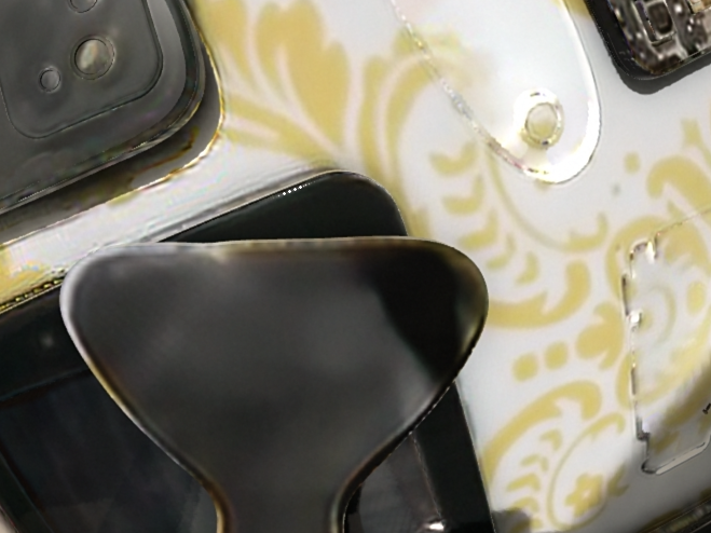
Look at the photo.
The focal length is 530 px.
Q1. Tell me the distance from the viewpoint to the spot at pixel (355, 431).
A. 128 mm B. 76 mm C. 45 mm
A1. B.

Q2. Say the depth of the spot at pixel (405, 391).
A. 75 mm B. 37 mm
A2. A.

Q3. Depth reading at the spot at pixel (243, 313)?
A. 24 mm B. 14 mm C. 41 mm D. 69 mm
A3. D.

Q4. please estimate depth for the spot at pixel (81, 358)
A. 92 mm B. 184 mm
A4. A.

